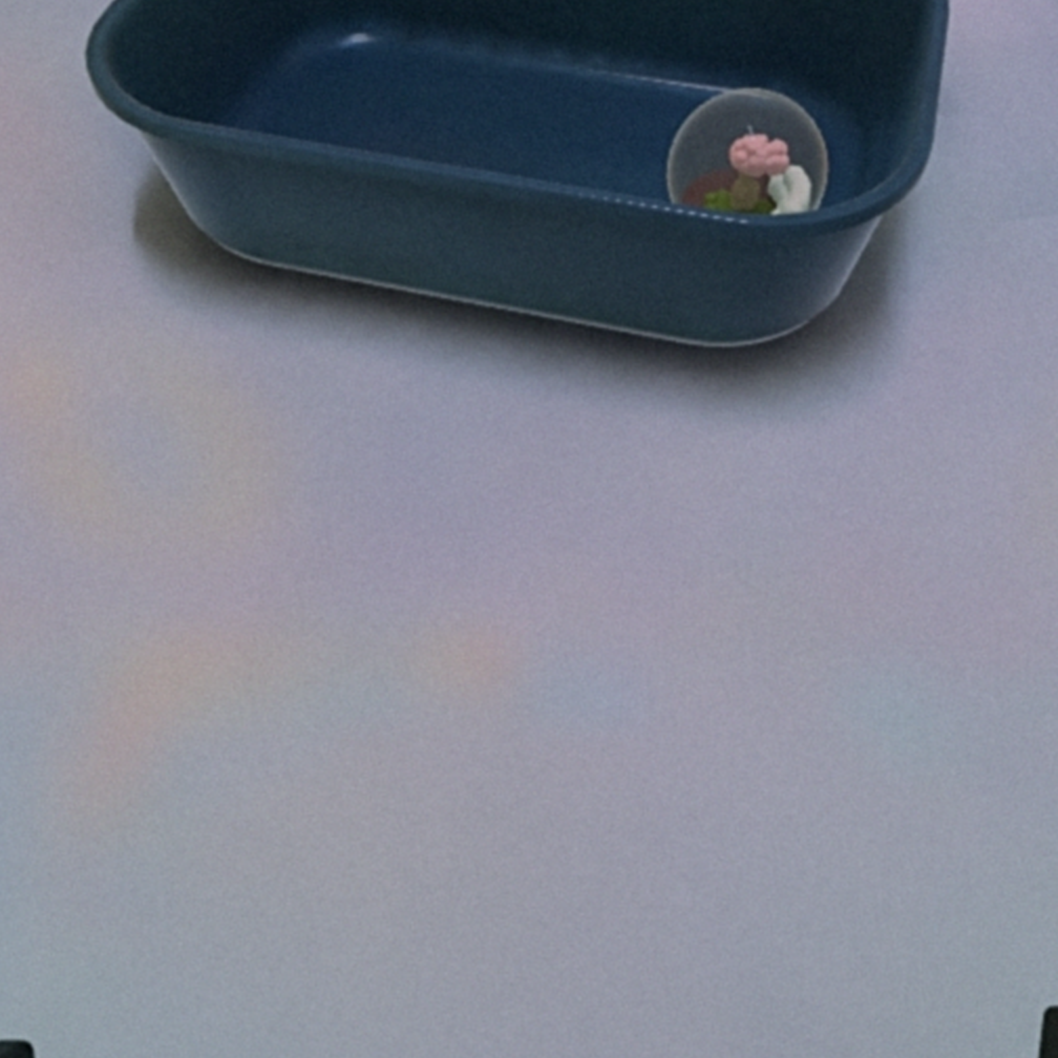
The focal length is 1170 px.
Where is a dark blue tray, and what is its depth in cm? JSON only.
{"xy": [366, 95], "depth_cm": 42.8}
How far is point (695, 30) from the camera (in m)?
0.421
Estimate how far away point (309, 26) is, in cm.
44.0
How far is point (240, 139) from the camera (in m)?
0.315
